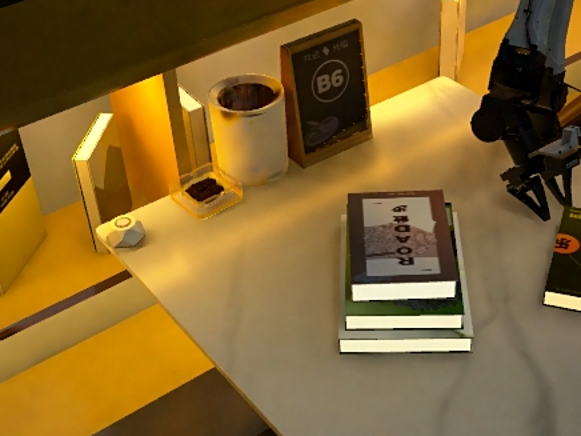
**Question:** Estimate the distance between the camera and the sign at (317, 59). A rough figure will do.
**Answer:** 6 feet

**Question:** Estimate the distance between the camera and the white round container at (235, 100). A rough figure will do.
**Answer:** 6 feet

**Question:** Estimate the distance between the camera and the surface at (172, 31). A rough figure will do.
**Answer:** 5 feet

**Question:** Estimate the distance between the camera and the small book at (108, 200). A rough figure will do.
**Answer:** 6 feet

